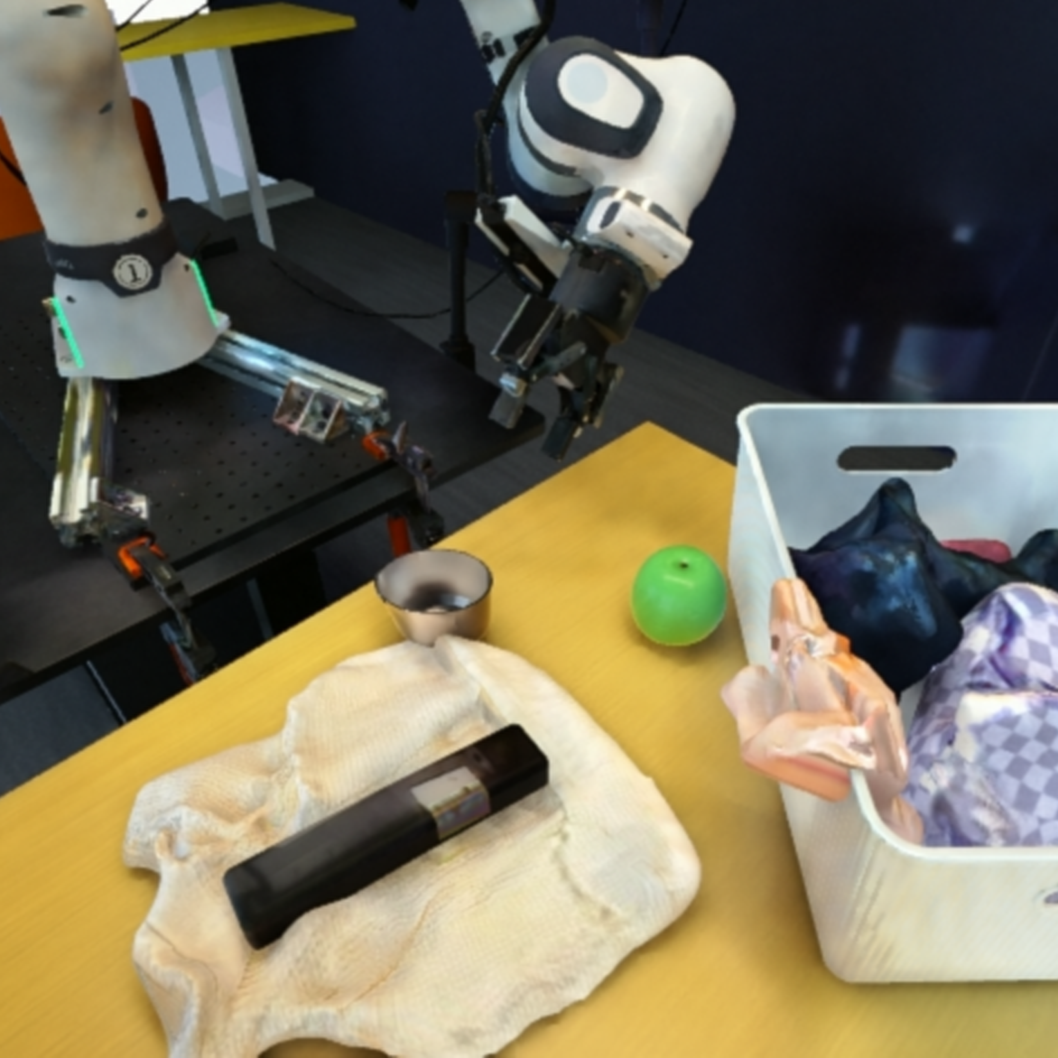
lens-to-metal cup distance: 71 cm
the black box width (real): 5 cm
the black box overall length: 21 cm
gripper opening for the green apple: 8 cm
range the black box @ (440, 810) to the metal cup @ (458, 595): 22 cm
